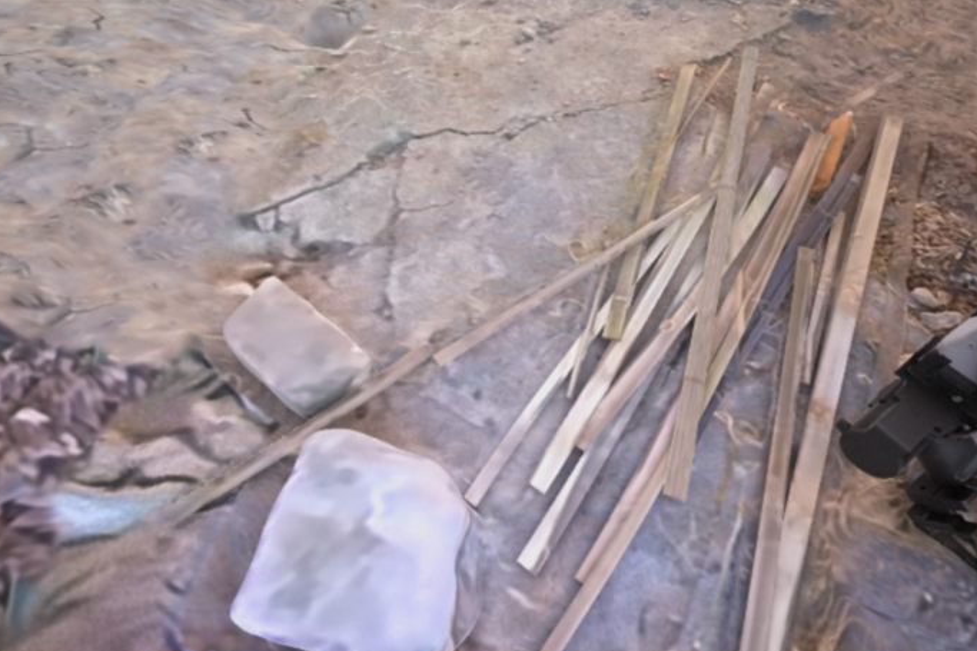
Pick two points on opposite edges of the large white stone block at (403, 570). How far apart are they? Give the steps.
Real size ≈ 26.7 cm
Edges: (267, 518), (481, 600)
Size in the image = √((481 − 267)² + (600 − 518)²) = 229 px
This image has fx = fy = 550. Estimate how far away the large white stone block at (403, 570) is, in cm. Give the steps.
Distance = focal length × real size / size in the image = 550 × 26.7 / 229 = 64.1 cm
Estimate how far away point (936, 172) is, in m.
0.972
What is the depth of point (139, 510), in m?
0.687
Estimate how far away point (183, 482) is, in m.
0.699
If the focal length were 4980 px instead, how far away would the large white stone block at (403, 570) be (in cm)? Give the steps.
Distance = focal length × real size / size in the image = 4980 × 26.7 / 229 = 580.6 cm
